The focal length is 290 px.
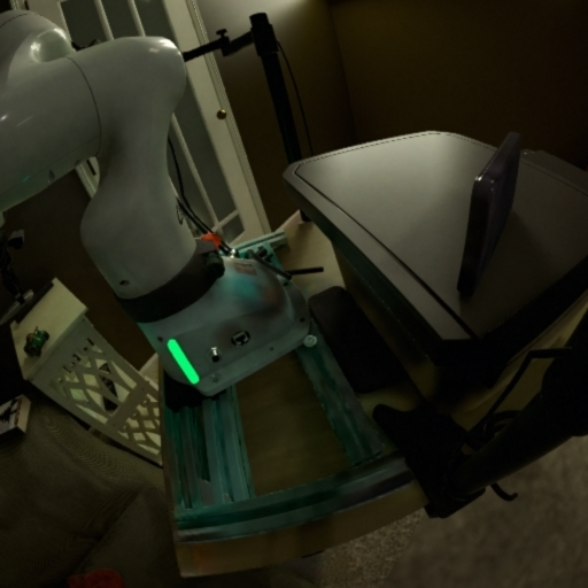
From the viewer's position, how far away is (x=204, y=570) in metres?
0.212

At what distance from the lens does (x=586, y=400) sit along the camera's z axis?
0.064m

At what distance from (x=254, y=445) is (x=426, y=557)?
83.6 cm

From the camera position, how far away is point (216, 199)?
1.485 meters

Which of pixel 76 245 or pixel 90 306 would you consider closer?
pixel 76 245

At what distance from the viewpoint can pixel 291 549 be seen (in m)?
0.224

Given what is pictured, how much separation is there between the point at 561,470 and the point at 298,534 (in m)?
1.109

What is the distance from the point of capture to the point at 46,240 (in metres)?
0.825

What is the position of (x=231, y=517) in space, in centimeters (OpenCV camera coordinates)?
(-6.6, 23.5, 24.0)

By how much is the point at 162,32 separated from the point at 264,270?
139.7cm

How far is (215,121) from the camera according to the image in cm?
130.4

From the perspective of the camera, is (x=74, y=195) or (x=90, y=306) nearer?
(x=74, y=195)

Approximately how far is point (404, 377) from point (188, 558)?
0.353m

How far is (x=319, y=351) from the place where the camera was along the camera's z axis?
0.364 m

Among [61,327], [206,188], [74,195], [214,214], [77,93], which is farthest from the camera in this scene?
[214,214]

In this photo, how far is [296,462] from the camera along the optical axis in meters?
0.300

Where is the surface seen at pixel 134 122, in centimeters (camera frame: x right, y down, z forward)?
(-13.8, -14.9, 19.7)
